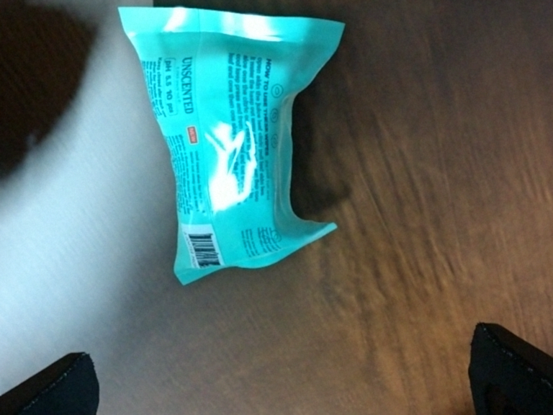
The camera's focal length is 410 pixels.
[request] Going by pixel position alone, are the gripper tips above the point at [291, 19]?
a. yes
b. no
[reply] b
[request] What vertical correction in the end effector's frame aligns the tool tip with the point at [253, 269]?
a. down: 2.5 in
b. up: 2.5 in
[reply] a
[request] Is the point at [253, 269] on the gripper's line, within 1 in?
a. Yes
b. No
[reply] b
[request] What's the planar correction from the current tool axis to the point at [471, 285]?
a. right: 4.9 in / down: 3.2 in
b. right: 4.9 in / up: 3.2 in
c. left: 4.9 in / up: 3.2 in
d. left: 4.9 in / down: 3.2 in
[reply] a
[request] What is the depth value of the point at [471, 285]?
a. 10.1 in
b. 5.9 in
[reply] a
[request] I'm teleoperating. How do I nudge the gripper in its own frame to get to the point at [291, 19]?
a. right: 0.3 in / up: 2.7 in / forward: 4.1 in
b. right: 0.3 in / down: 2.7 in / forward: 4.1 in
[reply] a
